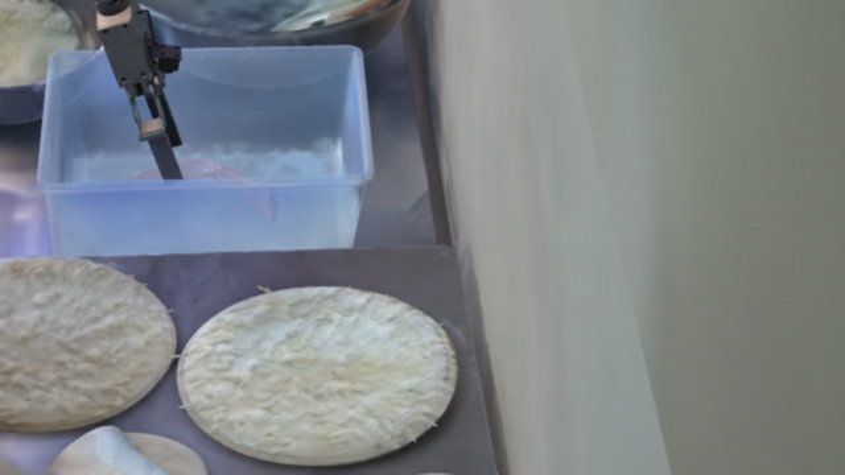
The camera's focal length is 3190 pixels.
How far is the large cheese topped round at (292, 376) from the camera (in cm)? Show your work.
Physical size ≈ 29.0 cm
Edge pixels: (176, 376), (458, 376)
Apparent size = 458 − 176 = 282 px
Distance = focal length × physical size / apparent size = 3190 × 29.0 / 282 = 328.0 cm
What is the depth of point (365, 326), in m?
3.350
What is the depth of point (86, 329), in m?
3.334
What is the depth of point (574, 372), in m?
2.701
